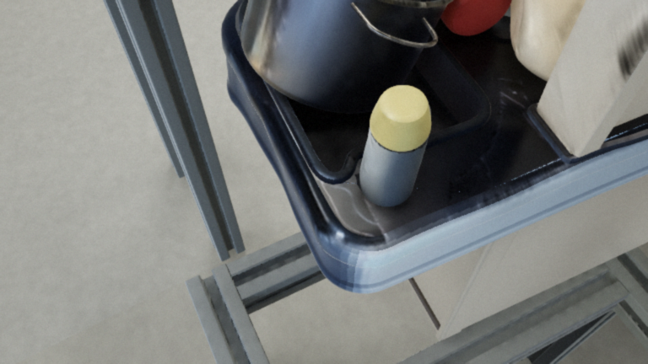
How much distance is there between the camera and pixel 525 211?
0.269 m

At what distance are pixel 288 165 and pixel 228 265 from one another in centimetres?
26.1

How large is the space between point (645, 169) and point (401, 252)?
152 mm

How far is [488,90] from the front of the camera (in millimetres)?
277

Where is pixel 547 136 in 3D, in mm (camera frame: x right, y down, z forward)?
(103, -21, 258)

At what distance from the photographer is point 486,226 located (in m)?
0.261

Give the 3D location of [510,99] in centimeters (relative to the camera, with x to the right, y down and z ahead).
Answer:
(9.1, -4.0, 27.3)

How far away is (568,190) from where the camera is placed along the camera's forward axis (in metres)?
0.274

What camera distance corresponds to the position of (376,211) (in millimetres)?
240

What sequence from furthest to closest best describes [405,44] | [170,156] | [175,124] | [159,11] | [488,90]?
1. [170,156]
2. [175,124]
3. [159,11]
4. [488,90]
5. [405,44]

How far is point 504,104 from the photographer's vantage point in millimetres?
271

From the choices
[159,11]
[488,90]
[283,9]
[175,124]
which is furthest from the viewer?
[175,124]

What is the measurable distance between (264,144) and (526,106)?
136 millimetres

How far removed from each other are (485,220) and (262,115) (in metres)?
0.116

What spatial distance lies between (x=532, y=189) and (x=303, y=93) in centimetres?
11.3

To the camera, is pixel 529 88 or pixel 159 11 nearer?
pixel 529 88

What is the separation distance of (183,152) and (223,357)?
23.1cm

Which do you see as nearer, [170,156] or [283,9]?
[283,9]

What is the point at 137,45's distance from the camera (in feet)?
1.524

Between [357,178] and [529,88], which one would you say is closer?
[357,178]

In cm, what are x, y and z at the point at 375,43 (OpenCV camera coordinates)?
(2.2, -6.0, 24.3)

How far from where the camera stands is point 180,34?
47.7 cm

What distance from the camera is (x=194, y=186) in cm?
64.5
